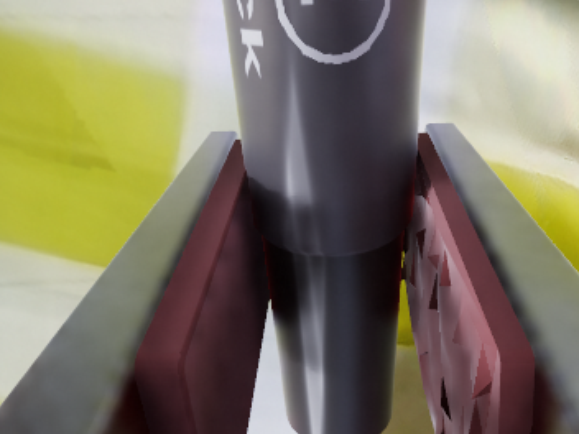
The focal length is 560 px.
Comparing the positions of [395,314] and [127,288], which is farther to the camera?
[395,314]

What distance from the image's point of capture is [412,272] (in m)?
0.064

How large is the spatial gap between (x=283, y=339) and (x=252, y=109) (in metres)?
0.029

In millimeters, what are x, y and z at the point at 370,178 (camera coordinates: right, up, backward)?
(8, 4, -54)

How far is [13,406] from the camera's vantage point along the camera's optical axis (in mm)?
30

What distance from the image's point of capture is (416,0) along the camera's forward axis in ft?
0.163

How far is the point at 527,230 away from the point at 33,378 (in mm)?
36

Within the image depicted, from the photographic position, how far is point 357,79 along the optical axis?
49 mm

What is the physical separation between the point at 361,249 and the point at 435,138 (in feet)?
0.056

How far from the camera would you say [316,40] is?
4.7cm

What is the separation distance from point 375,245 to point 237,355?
18 millimetres

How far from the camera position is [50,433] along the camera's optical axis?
0.028 meters

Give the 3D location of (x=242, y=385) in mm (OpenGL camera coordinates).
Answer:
(-4, -16, -53)

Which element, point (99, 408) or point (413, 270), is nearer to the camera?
point (99, 408)

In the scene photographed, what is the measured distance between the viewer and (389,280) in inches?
2.46

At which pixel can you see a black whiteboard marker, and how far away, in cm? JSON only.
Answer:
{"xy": [341, 7], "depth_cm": 4.6}

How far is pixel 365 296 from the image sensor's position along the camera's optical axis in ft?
0.201
